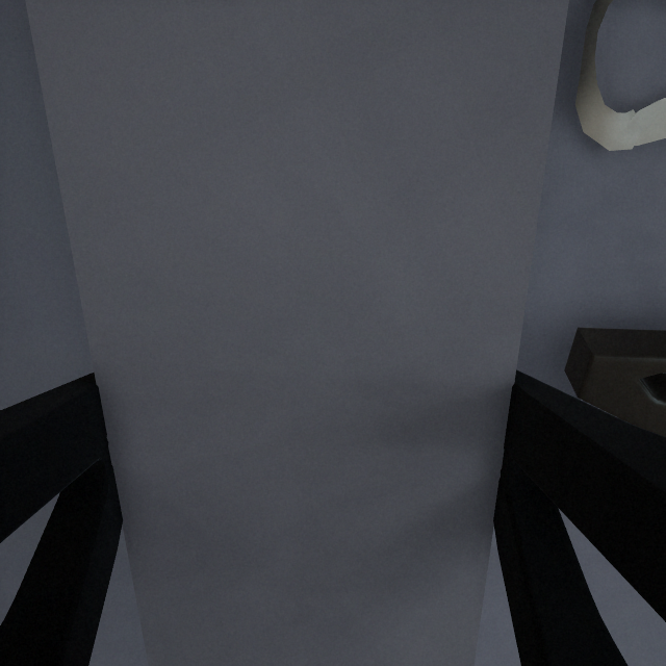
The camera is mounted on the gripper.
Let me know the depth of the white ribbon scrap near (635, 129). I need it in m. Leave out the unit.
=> 0.133
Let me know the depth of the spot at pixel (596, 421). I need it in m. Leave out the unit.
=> 0.077
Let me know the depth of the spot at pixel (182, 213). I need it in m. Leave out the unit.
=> 0.084
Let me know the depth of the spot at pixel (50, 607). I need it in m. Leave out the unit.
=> 0.089
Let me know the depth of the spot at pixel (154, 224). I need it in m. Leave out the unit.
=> 0.084
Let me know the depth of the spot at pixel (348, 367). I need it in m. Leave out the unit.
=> 0.094
